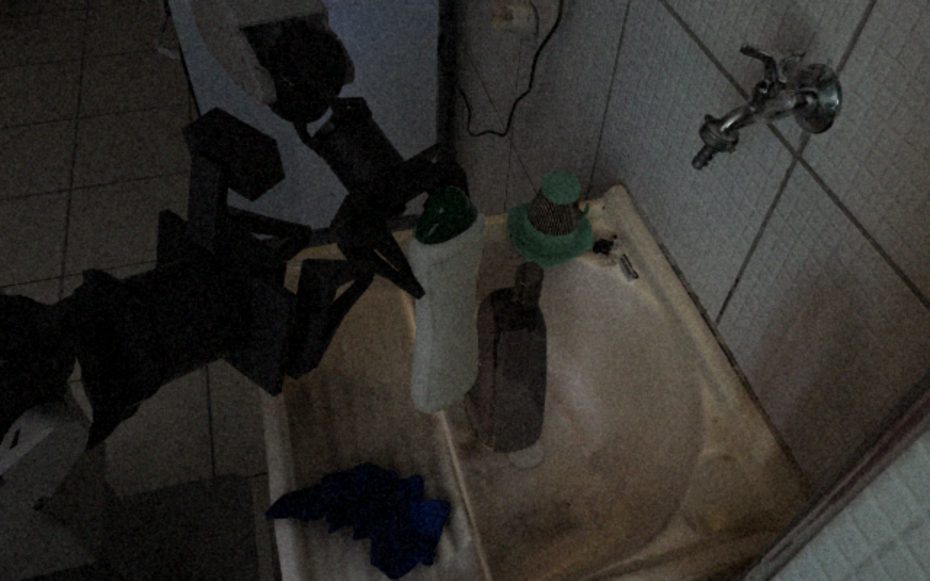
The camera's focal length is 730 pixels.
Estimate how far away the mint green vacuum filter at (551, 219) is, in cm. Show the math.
Physical size ≈ 11.2 cm
Endpoints: (510, 237), (588, 205)
Size in pixels = √((588 − 510)² + (237 − 205)²) = 84 px
Depth = focal length × physical size ÷ size in pixels = 730 × 11.2 ÷ 84 = 97.3 cm
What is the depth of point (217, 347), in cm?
37.5
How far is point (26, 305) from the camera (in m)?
0.30
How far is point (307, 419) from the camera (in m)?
0.82
